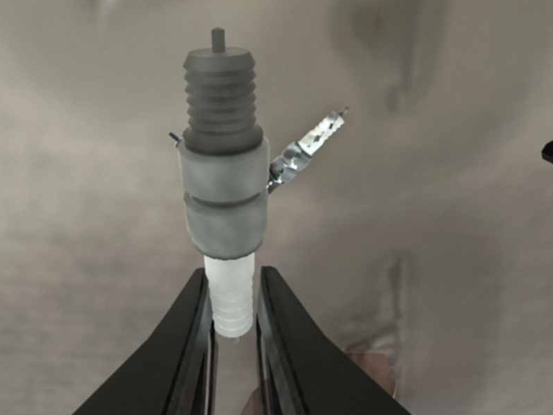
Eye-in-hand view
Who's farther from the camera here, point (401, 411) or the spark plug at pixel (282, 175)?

the spark plug at pixel (282, 175)

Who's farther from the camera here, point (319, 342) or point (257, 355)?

point (257, 355)

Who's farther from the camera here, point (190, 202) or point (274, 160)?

point (274, 160)

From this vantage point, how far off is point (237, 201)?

7cm

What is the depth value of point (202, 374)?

9cm

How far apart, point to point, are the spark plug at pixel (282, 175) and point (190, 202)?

17cm

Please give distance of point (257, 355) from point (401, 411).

5cm

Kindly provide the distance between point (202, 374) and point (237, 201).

5cm

